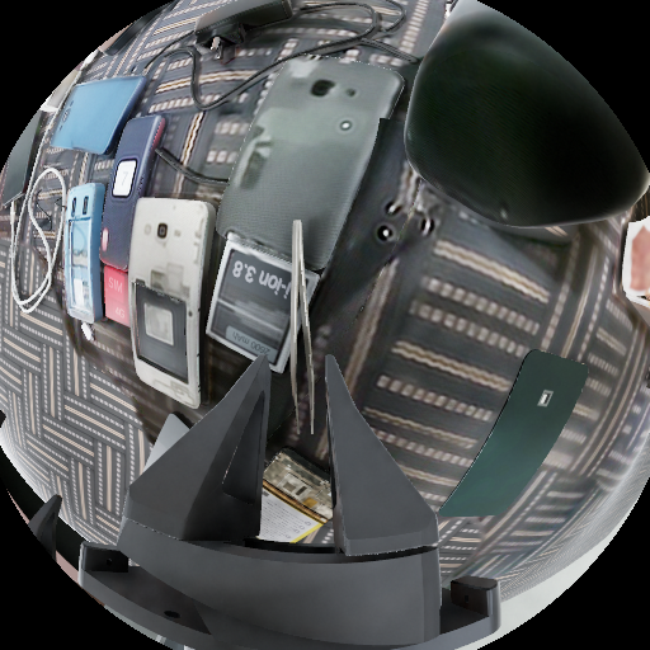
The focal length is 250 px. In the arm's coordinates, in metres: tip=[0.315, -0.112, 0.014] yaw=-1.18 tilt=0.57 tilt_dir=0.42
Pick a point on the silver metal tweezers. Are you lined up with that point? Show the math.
Silver metal tweezers: pixel (296, 268)
Where the gripper would land: (303, 347)
Offset right in the picture ≈ 0.000 m
Offset up in the picture ≈ 0.041 m
Picture right, in the arm's axes = (cos(yaw), sin(yaw)) = (cos(-1.18), sin(-1.18)) = (0.381, -0.925)
Picture up, in the arm's axes = (-sin(yaw), cos(yaw)) = (0.925, 0.381)
Move = offset right × picture right + offset up × picture up = 0.000 × (0.381, -0.925) + 0.041 × (0.925, 0.381) = (0.038, 0.016) m
New position = tip + move = (0.315, -0.112) + (0.038, 0.016) = (0.353, -0.096) m
Length of the move = √(0.038² + 0.016²) = 0.041 m
Lined up (within 0.02 m)? 0.041 ≥ 0.02, so no
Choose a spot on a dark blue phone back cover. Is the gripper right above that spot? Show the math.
Dark blue phone back cover: pixel (132, 156)
Where the gripper would land: (303, 347)
Offset right in the picture ≈ -0.123 m
Offset up in the picture ≈ 0.132 m
Picture right, in the arm's axes = (cos(yaw), sin(yaw)) = (cos(-1.18), sin(-1.18)) = (0.381, -0.925)
Picture up, in the arm's axes = (-sin(yaw), cos(yaw)) = (0.925, 0.381)
Move = offset right × picture right + offset up × picture up = -0.123 × (0.381, -0.925) + 0.132 × (0.925, 0.381) = (0.075, 0.164) m
New position = tip + move = (0.315, -0.112) + (0.075, 0.164) = (0.390, 0.052) m
Length of the move = √(0.075² + 0.164²) = 0.180 m
Lined up (within 0.02 m)? 0.180 ≥ 0.02, so no
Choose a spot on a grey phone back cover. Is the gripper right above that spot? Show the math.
Grey phone back cover: pixel (304, 118)
Where the gripper would land: (303, 347)
Offset right in the picture ≈ 0.001 m
Offset up in the picture ≈ 0.121 m
Picture right, in the arm's axes = (cos(yaw), sin(yaw)) = (cos(-1.18), sin(-1.18)) = (0.381, -0.925)
Picture up, in the arm's axes = (-sin(yaw), cos(yaw)) = (0.925, 0.381)
Move = offset right × picture right + offset up × picture up = 0.001 × (0.381, -0.925) + 0.121 × (0.925, 0.381) = (0.112, 0.045) m
New position = tip + move = (0.315, -0.112) + (0.112, 0.045) = (0.427, -0.067) m
Length of the move = √(0.112² + 0.045²) = 0.121 m
Lined up (within 0.02 m)? 0.121 ≥ 0.02, so no
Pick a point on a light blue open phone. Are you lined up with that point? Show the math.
Light blue open phone: pixel (84, 241)
Where the gripper would land: (303, 347)
Offset right in the picture ≈ -0.192 m
Offset up in the picture ≈ 0.081 m
Picture right, in the arm's axes = (cos(yaw), sin(yaw)) = (cos(-1.18), sin(-1.18)) = (0.381, -0.925)
Picture up, in the arm's axes = (-sin(yaw), cos(yaw)) = (0.925, 0.381)
Move = offset right × picture right + offset up × picture up = -0.192 × (0.381, -0.925) + 0.081 × (0.925, 0.381) = (0.002, 0.208) m
New position = tip + move = (0.315, -0.112) + (0.002, 0.208) = (0.317, 0.096) m
Length of the move = √(0.002² + 0.208²) = 0.208 m
Lined up (within 0.02 m)? 0.208 ≥ 0.02, so no
